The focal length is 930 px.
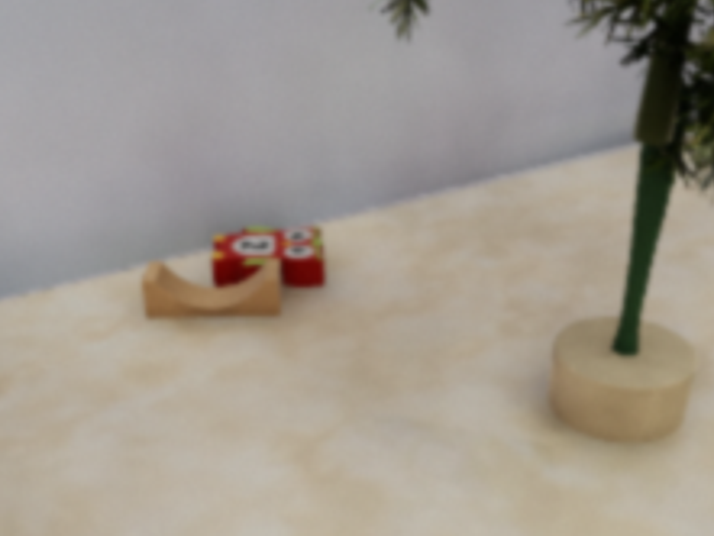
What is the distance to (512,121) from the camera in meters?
0.68

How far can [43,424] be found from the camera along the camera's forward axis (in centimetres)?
41.9

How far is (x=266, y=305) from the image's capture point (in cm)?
50.5

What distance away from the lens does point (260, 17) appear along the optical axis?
557 mm

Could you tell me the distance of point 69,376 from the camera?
17.94 inches

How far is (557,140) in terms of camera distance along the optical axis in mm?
711

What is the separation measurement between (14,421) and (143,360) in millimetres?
73

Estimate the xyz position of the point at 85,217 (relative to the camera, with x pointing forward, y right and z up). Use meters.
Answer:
(0.545, -0.158, 0.027)

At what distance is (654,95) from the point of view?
0.35m

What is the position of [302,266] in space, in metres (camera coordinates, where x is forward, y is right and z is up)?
(0.533, -0.031, -0.001)

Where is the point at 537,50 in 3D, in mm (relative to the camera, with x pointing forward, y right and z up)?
(670, 124, 146)

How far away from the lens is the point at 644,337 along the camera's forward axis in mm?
425

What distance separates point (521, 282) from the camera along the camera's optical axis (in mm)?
543
